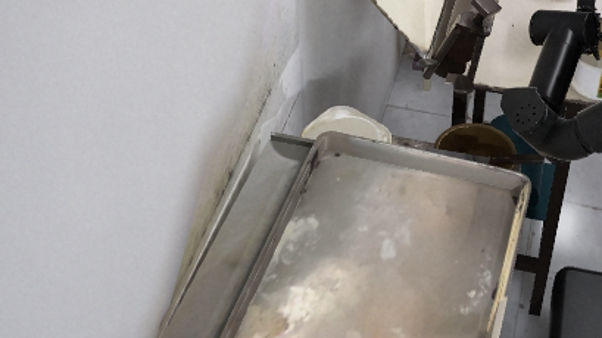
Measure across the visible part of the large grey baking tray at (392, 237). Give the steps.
Real span ≈ 47.2 cm
Edges: (254, 265), (503, 319)
Span in the image = √((503 − 254)² + (319 − 265)²) = 255 px
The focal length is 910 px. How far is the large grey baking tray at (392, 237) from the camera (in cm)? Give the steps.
Distance from the camera = focal length × real span / span in the image = 910 × 47.2 / 255 = 168.4 cm
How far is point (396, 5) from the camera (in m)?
2.266
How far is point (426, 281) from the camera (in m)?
1.715
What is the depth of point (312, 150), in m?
1.952
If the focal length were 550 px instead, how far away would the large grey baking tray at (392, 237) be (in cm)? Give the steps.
Distance from the camera = focal length × real span / span in the image = 550 × 47.2 / 255 = 101.8 cm
